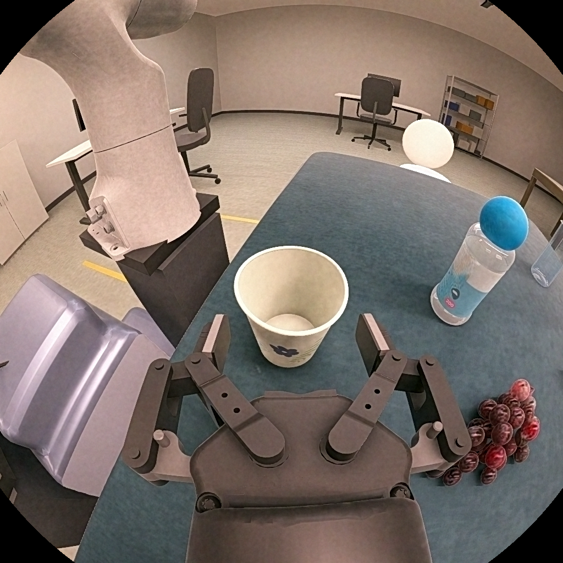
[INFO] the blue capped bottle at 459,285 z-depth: 19.2 cm
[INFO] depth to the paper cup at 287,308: 22.6 cm
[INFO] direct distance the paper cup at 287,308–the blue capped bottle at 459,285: 17.4 cm
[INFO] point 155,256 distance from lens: 27.7 cm
